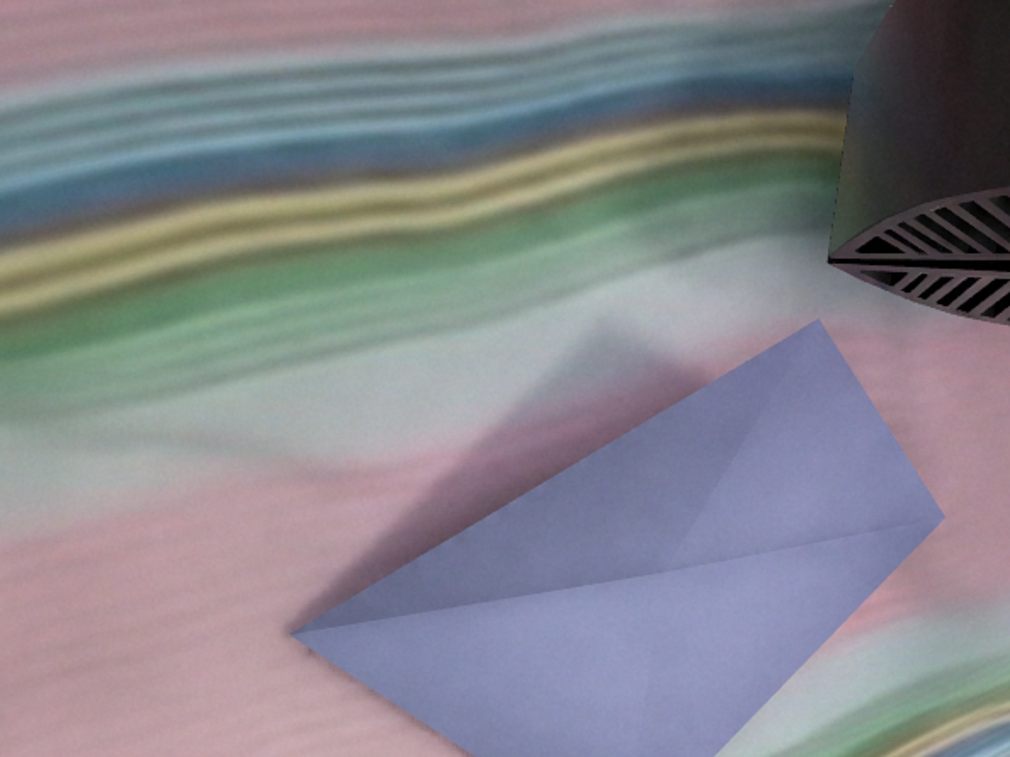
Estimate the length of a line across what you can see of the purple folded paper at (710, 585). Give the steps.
Actual size ~ 7.1 cm
Edge pixels: (451, 741), (912, 464)
Size in pixels = sqrt((912 - 451)**2 + (741 - 464)**2) = 538 px
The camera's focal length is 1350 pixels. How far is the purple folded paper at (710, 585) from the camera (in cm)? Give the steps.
Depth = focal length * actual size / size in pixels = 1350 * 7.1 / 538 = 17.8 cm
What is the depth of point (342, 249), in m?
0.141
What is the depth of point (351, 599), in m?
0.154
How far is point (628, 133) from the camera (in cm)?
15.2
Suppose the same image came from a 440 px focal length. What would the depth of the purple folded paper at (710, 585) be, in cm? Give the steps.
Depth = focal length * actual size / size in pixels = 440 * 7.1 / 538 = 5.8 cm
